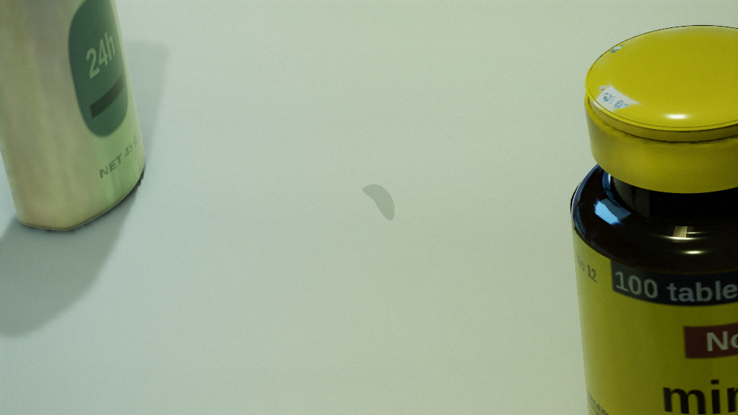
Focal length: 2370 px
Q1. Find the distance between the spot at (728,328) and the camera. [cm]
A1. 44.4

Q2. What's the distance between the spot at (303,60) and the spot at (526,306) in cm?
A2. 15.0

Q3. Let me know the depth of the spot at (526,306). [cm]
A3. 57.6

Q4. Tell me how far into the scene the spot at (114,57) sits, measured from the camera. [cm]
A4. 62.6

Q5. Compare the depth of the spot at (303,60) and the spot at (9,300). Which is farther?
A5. spot at (303,60)

